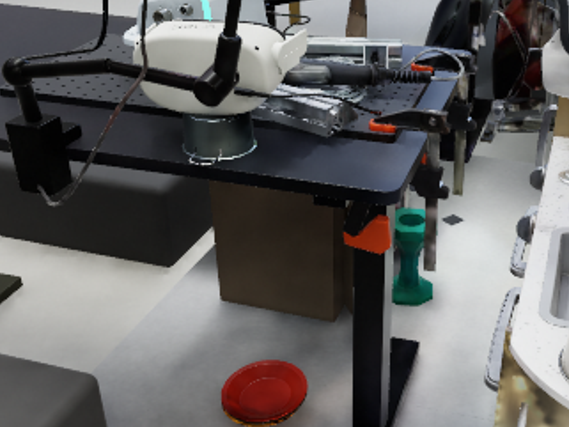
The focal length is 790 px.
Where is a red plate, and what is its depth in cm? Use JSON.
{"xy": [254, 399], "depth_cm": 162.3}
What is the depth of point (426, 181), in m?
1.093
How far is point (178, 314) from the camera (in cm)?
190.5
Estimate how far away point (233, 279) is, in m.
1.912
